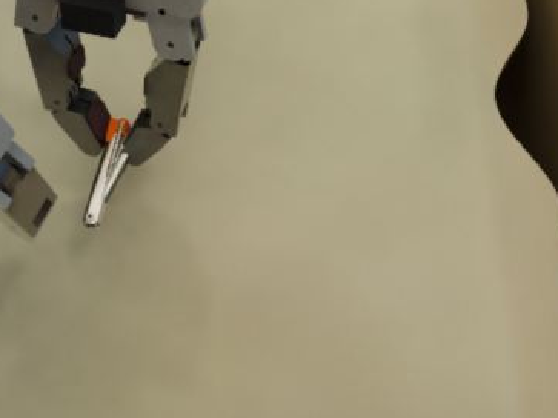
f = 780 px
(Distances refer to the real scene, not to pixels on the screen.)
Straight-line distance, the point at column 440, row 308 to the point at column 117, row 235: 29.4 cm.
The direct distance between the point at column 532, row 408 and the silver stapler at column 120, row 128 works out to 41.2 cm.
From the viewpoint of this photo, the silver stapler at column 120, row 128 is 67.1 cm away.
